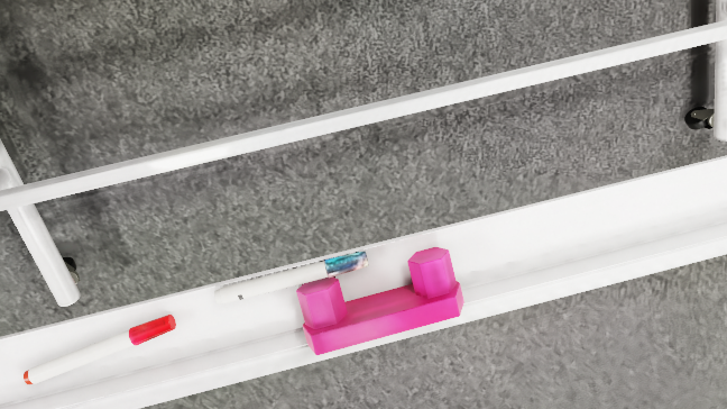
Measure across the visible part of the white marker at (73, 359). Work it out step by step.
True span ~ 9.9 cm
Edge pixels: (23, 379), (129, 338)
Span in the image = sqrt((129 - 23)**2 + (379 - 338)**2) = 114 px
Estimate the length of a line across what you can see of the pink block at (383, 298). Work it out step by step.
True span ~ 13.7 cm
Edge pixels: (304, 321), (455, 279)
Span in the image = sqrt((455 - 304)**2 + (321 - 279)**2) = 157 px
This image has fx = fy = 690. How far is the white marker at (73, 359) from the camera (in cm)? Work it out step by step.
Distance = focal length * true span / span in the image = 690 * 9.9 / 114 = 59.9 cm
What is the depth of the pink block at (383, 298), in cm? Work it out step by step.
Distance = focal length * true span / span in the image = 690 * 13.7 / 157 = 60.2 cm
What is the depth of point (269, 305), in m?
0.622
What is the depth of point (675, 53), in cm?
134.6
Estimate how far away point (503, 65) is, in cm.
129.2
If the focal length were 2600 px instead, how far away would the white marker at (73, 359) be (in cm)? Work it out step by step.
Distance = focal length * true span / span in the image = 2600 * 9.9 / 114 = 225.8 cm
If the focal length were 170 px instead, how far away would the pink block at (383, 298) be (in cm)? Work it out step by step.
Distance = focal length * true span / span in the image = 170 * 13.7 / 157 = 14.8 cm
